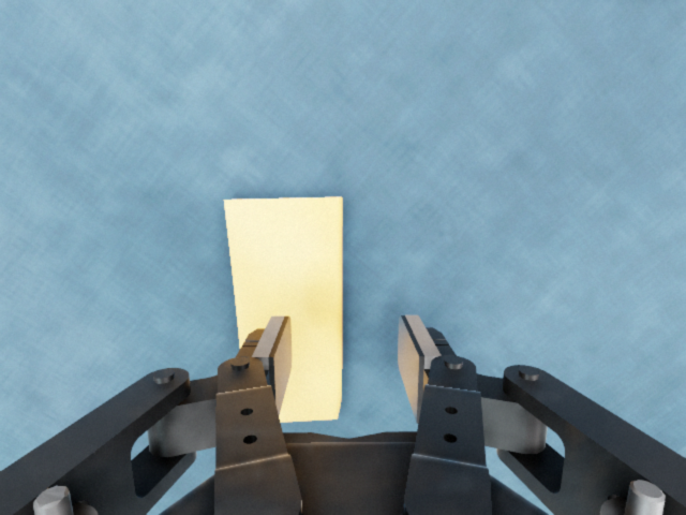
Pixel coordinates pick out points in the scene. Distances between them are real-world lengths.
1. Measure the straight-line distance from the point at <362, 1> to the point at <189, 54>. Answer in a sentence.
It comes to 6.0 cm.
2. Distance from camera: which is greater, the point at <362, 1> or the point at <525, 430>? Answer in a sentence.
The point at <362, 1> is farther.
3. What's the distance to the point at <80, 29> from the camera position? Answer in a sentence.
The depth is 13.5 cm.
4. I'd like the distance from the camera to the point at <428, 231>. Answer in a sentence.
The camera is 16.4 cm from the point at <428, 231>.
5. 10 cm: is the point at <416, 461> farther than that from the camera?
No
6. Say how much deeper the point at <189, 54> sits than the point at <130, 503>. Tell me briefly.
Something like 4.9 cm.
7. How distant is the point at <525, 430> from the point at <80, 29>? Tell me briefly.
Around 17.9 cm, point to point.
